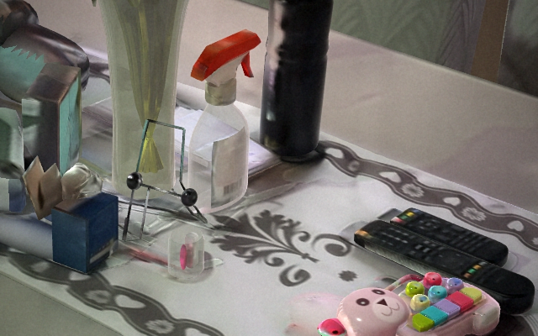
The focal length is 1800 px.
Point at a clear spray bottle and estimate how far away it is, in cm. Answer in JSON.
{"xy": [220, 153], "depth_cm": 195.5}
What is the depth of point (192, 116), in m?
2.16
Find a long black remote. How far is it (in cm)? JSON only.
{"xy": [424, 254], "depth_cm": 190.1}
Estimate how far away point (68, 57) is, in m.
2.15
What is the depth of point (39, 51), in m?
2.16
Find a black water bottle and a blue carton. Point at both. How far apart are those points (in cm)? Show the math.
Black water bottle: pixel (301, 84), depth ≈ 205.9 cm
Blue carton: pixel (84, 207), depth ≈ 186.7 cm
Offset in the image plane ≈ 26.6 cm
Depth offset = 205.9 - 186.7 = 19.2 cm
Straight-line distance = √(offset in the image plane² + depth offset²) = √(26.6² + 19.2²) = 32.8 cm
